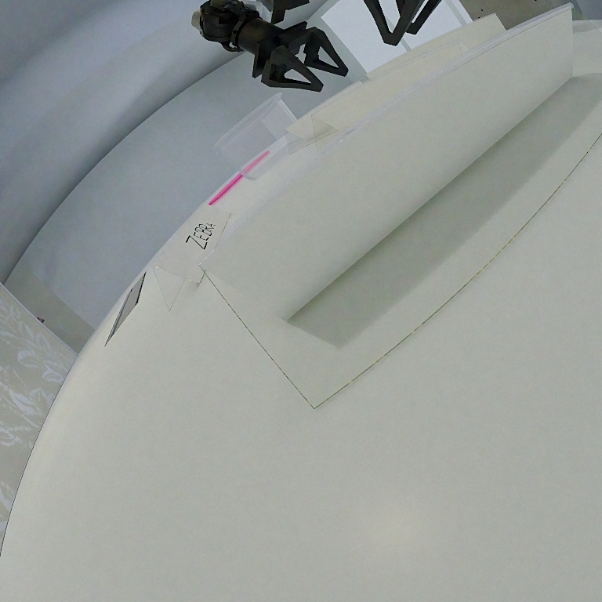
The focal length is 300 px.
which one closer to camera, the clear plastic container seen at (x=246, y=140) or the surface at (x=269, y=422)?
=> The surface at (x=269, y=422)
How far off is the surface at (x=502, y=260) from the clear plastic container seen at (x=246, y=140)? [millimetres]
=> About 501 millimeters
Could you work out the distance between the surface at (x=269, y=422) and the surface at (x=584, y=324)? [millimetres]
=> About 78 millimeters
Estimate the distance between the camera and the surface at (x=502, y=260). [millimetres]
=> About 60 millimeters
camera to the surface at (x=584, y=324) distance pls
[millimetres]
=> About 37 millimeters
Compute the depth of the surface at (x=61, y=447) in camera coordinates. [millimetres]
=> About 260 millimeters
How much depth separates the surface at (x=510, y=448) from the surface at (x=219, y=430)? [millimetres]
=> About 53 millimeters
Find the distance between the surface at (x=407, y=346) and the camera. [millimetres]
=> About 65 millimeters
